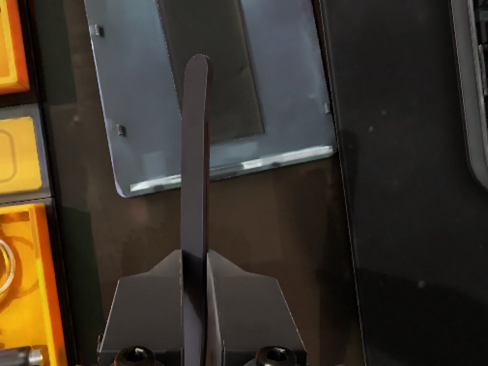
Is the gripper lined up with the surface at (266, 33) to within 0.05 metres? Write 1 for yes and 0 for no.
0
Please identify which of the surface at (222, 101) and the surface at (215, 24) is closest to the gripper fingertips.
Looks like the surface at (222, 101).
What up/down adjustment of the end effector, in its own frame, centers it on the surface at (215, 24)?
You'd move 0.063 metres up.
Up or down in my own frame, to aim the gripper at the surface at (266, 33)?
Go up.
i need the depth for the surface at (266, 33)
That's 0.187 metres.
